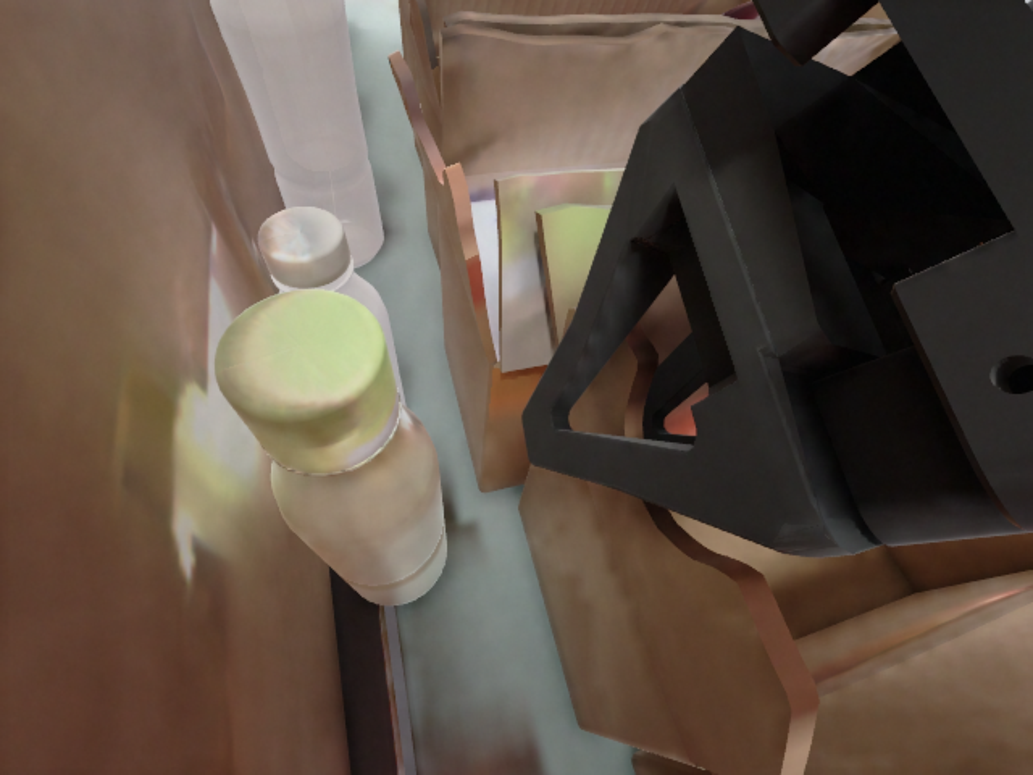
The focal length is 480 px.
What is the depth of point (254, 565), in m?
0.155
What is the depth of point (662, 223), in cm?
7.5
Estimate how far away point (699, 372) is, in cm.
12.6
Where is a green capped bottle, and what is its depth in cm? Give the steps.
Pixel: (360, 509)
Opposite edges: (300, 539), (440, 491)
Size in pixels = √((440 − 300)² + (539 − 491)²) = 148 px
Actual size ≈ 4.5 cm
Distance = focal length × actual size ÷ size in pixels = 480 × 4.5 ÷ 148 = 14.6 cm
